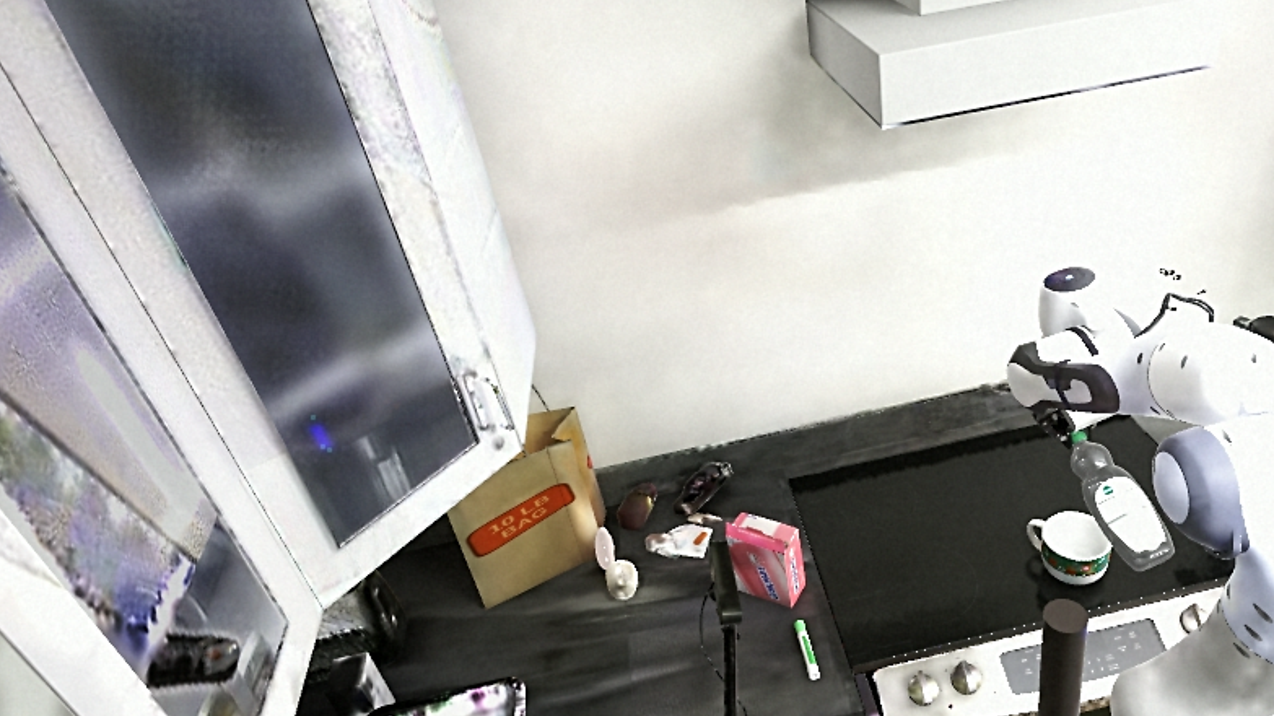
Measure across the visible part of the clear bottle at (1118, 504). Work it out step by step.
Physical size ≈ 21.9 cm
Endpoints: (1077, 442), (1158, 564)
Size in the image = √((1158 − 1077)² + (564 − 442)²) = 146 px
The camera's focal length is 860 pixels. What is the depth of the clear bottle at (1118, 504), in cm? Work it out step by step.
Depth = focal length × physical size ÷ size in the image = 860 × 21.9 ÷ 146 = 129.0 cm
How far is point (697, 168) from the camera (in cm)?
158.5
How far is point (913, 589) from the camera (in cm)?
163.0
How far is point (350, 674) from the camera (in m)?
1.467
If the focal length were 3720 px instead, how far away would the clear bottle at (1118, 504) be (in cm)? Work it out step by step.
Depth = focal length × physical size ÷ size in the image = 3720 × 21.9 ÷ 146 = 558.0 cm
